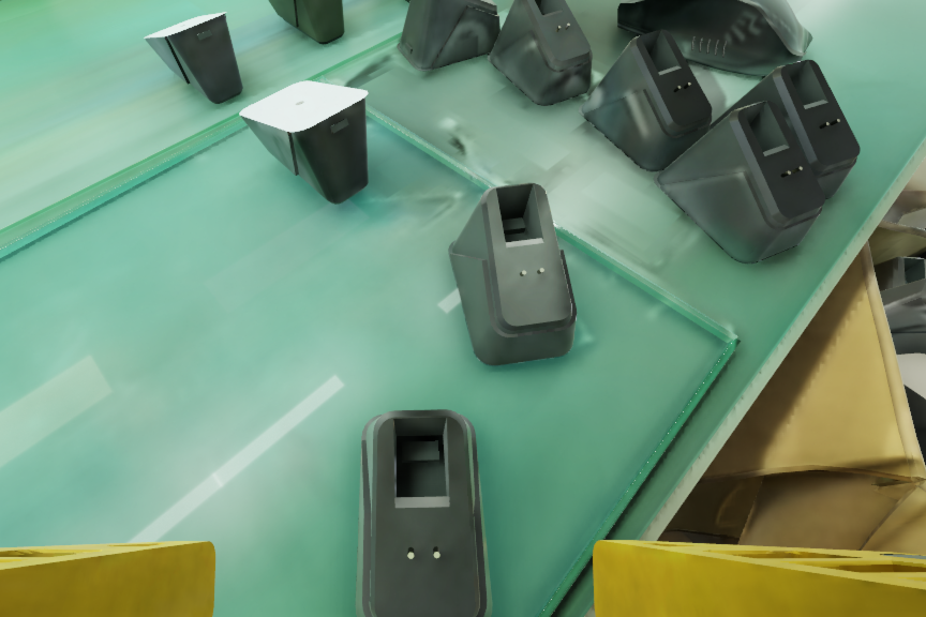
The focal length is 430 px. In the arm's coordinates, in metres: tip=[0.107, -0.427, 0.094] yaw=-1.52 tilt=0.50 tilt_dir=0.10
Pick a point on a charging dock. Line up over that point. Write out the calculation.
Charging dock: at (411, 506)
Where the gripper would land: (408, 578)
Error right in the image ≈ 0.001 m
Error up in the image ≈ 0.016 m
Image right, in the arm's axes = (cos(yaw), sin(yaw)) = (cos(-1.52), sin(-1.52)) = (0.051, -0.999)
Image up, in the arm's axes = (-sin(yaw), cos(yaw)) = (0.999, 0.051)
Move = error right × image right + error up × image up = 0.001 × (0.051, -0.999) + 0.016 × (0.999, 0.051) = (0.016, 0.000) m
New position = tip + move = (0.107, -0.427) + (0.016, 0.000) = (0.123, -0.427) m
Distance to move = √(0.016² + 0.000²) = 0.016 m
Lined up before moving (within 0.02 m)? 0.016 < 0.02, so yes
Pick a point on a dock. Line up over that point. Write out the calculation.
Dock: at (631, 102)
Where the gripper would land: (408, 578)
Error right in the image ≈ 0.121 m
Error up in the image ≈ 0.216 m
Image right, in the arm's axes = (cos(yaw), sin(yaw)) = (cos(-1.52), sin(-1.52)) = (0.051, -0.999)
Image up, in the arm's axes = (-sin(yaw), cos(yaw)) = (0.999, 0.051)
Move = error right × image right + error up × image up = 0.121 × (0.051, -0.999) + 0.216 × (0.999, 0.051) = (0.222, -0.110) m
New position = tip + move = (0.107, -0.427) + (0.222, -0.110) = (0.329, -0.537) m
Distance to move = √(0.222² + (-0.110)²) = 0.248 m
Lined up before moving (within 0.02 m)? 0.248 ≥ 0.02, so no
